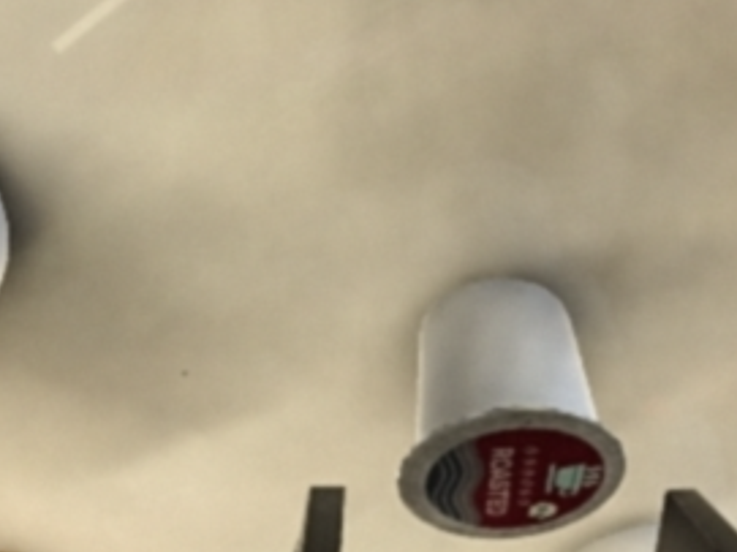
> From the camera's point of view, which is nearer: point (145, 409) or point (99, 63)?
Point (99, 63).
> Let me know the depth of point (91, 91). (in cm)
About 16.1 cm.
> How far back from the lens is point (572, 194) in cm?
About 17.8 cm.
